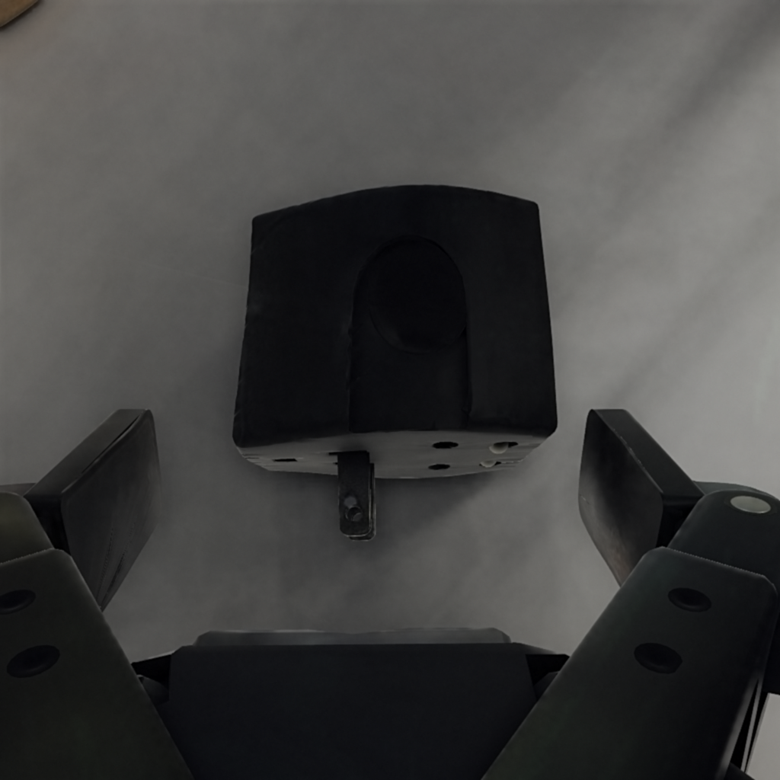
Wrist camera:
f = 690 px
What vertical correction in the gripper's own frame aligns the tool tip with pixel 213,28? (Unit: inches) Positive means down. -3.6
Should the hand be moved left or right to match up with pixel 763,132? right
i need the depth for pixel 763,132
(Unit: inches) 8.1
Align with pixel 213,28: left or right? left
